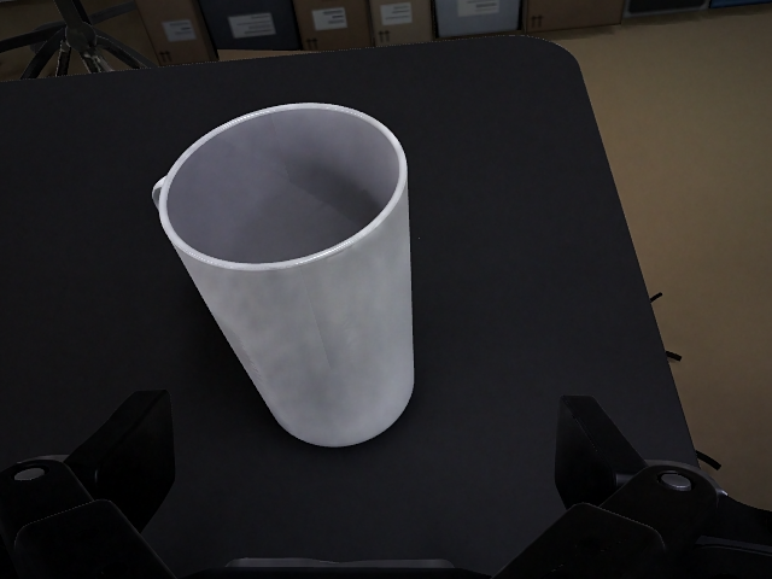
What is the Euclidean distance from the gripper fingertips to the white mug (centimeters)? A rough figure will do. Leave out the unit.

15

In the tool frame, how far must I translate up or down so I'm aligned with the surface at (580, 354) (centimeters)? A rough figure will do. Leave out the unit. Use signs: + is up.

-4

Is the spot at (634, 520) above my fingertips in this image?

no

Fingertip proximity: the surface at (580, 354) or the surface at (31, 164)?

surface at (580, 354)

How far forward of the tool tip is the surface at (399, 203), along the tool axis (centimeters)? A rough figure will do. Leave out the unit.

6

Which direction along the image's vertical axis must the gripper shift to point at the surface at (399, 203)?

up

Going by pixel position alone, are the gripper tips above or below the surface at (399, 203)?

below

